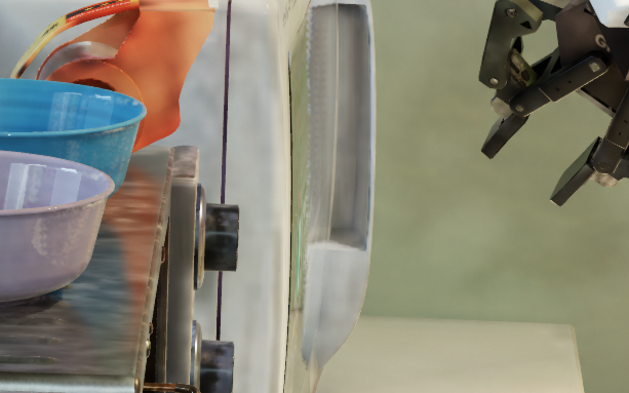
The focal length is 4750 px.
Q: Let me know the depth of the surface at x=45, y=343. Answer in m. Answer in a sentence.
A: The z-distance from the camera to the surface at x=45, y=343 is 1.70 m.
Q: I want the depth gap: how far behind the orange-red tape dispenser @ x=132, y=45 is the surface at x=333, y=125 in m? Answer in a sentence.
A: The distance from the camera to the surface at x=333, y=125 exceeds that to the orange-red tape dispenser @ x=132, y=45 by 0.53 m.
Q: The orange-red tape dispenser @ x=132, y=45 to the surface at x=75, y=316, how far in m? Answer in a sentence.
A: The Euclidean distance from the orange-red tape dispenser @ x=132, y=45 to the surface at x=75, y=316 measures 0.27 m.
Q: Estimate depth: the surface at x=41, y=315. Answer in m. Answer in a sentence.
A: From the lens, the surface at x=41, y=315 is about 1.75 m away.
